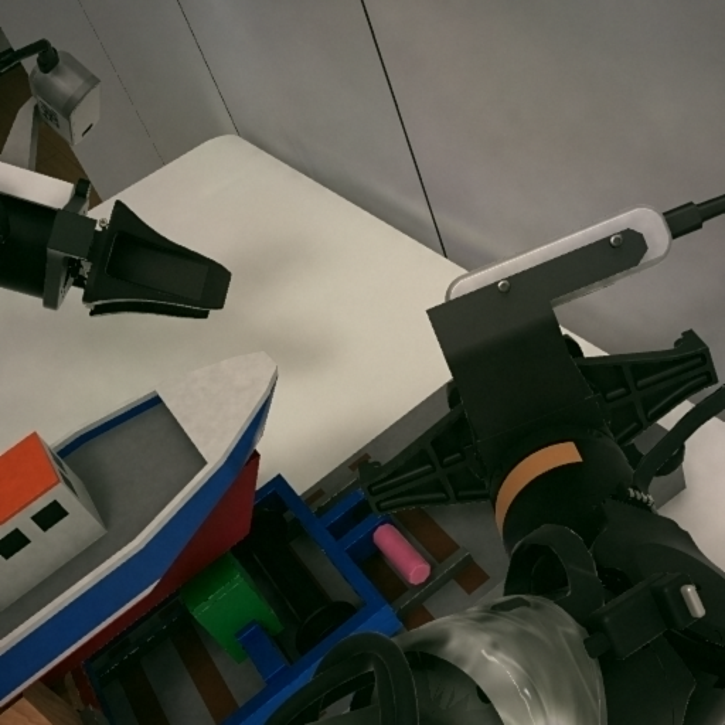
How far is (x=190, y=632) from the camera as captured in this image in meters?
0.528

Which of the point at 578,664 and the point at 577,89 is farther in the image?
the point at 577,89

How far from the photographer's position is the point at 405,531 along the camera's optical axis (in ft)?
1.704

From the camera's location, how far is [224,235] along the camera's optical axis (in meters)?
0.895

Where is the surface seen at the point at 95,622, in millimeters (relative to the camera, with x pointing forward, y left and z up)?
(385, 106, -103)

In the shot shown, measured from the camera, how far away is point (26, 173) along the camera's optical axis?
511 mm

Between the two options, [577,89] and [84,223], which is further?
[577,89]

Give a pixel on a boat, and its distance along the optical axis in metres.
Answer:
[70, 510], 0.390 metres

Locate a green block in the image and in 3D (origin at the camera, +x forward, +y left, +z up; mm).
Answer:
(207,592), at (447, 72, -106)

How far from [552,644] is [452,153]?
505 mm

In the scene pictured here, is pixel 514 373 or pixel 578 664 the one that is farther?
pixel 514 373

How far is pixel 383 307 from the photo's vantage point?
732 mm

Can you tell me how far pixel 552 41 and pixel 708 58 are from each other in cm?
10.7

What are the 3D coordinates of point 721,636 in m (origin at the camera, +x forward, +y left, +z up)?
(0.270, -0.100, -0.076)

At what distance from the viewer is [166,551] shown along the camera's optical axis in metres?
0.389

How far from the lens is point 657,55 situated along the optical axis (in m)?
0.453

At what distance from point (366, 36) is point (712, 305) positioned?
0.318 metres

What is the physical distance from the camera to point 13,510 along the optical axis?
0.378 metres

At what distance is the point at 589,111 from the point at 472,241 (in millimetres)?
228
